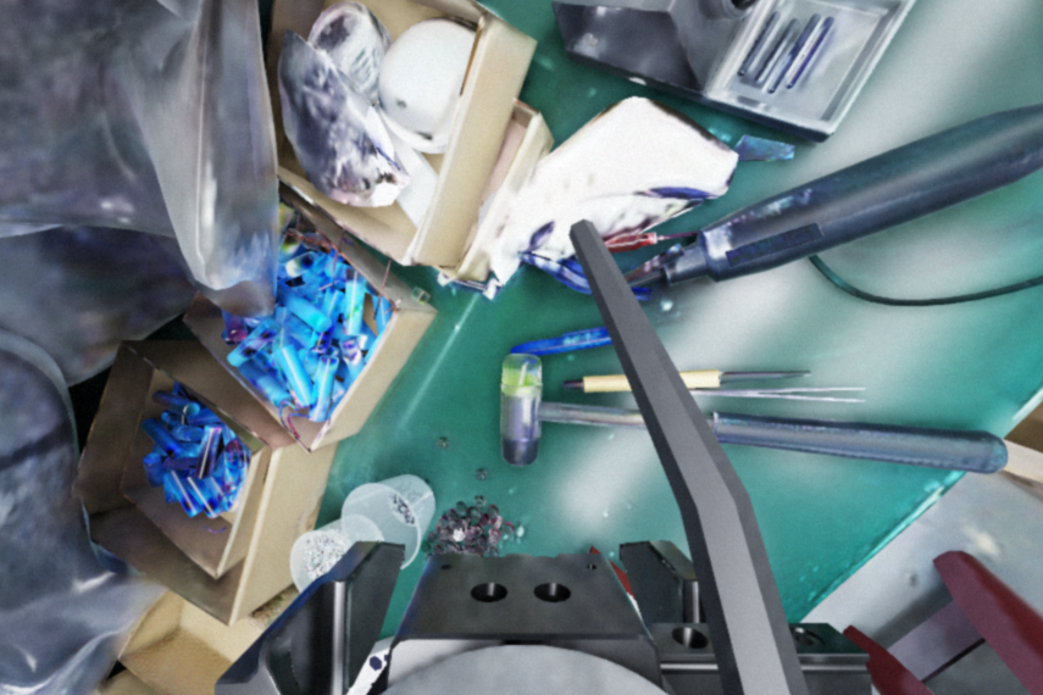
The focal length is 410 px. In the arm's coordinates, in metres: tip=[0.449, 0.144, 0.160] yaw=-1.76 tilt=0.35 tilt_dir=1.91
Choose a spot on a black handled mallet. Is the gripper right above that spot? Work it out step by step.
Black handled mallet: at (949, 446)
Going straight down, the gripper lands at: (574, 428)
Offset right in the picture ≈ 0.208 m
Offset up in the picture ≈ 0.014 m (as if seen from straight overhead; perspective puts the point's pixel below the landing spot)
Picture right, in the arm's axes = (cos(yaw), sin(yaw)) = (cos(-1.76), sin(-1.76)) = (-0.188, -0.982)
Picture up, in the arm's axes = (-sin(yaw), cos(yaw)) = (0.982, -0.188)
Move = offset right * picture right + offset up * picture up = 0.208 * (-0.188, -0.982) + 0.014 * (0.982, -0.188) = (-0.025, -0.207) m
Target = tip + move = (0.449, 0.144) + (-0.025, -0.207) = (0.424, -0.063) m
Distance to move = sqrt((-0.025)^2 + (-0.207)^2) = 0.209 m
Lined up (within 0.02 m)? 0.209 >= 0.02, so no
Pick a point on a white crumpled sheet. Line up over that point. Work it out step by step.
White crumpled sheet: at (623, 176)
Going straight down, the gripper lands at: (574, 428)
Offset right in the picture ≈ 0.032 m
Offset up in the picture ≈ 0.176 m
Picture right, in the arm's axes = (cos(yaw), sin(yaw)) = (cos(-1.76), sin(-1.76)) = (-0.188, -0.982)
Picture up, in the arm's axes = (-sin(yaw), cos(yaw)) = (0.982, -0.188)
Move = offset right * picture right + offset up * picture up = 0.032 * (-0.188, -0.982) + 0.176 * (0.982, -0.188) = (0.167, -0.065) m
Target = tip + move = (0.449, 0.144) + (0.167, -0.065) = (0.616, 0.079) m
Distance to move = sqrt(0.167^2 + (-0.065)^2) = 0.179 m
Lined up to begin with (within 0.02 m)? 0.179 >= 0.02, so no
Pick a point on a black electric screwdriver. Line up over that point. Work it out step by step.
Black electric screwdriver: at (759, 226)
Going straight down, the gripper lands at: (574, 428)
Offset right in the picture ≈ 0.105 m
Offset up in the picture ≈ 0.135 m
Picture right, in the arm's axes = (cos(yaw), sin(yaw)) = (cos(-1.76), sin(-1.76)) = (-0.188, -0.982)
Picture up, in the arm's axes = (-sin(yaw), cos(yaw)) = (0.982, -0.188)
Move = offset right * picture right + offset up * picture up = 0.105 * (-0.188, -0.982) + 0.135 * (0.982, -0.188) = (0.113, -0.128) m
Target = tip + move = (0.449, 0.144) + (0.113, -0.128) = (0.562, 0.016) m
Distance to move = sqrt(0.113^2 + (-0.128)^2) = 0.171 m
Lined up to begin with (within 0.02 m)? 0.171 >= 0.02, so no
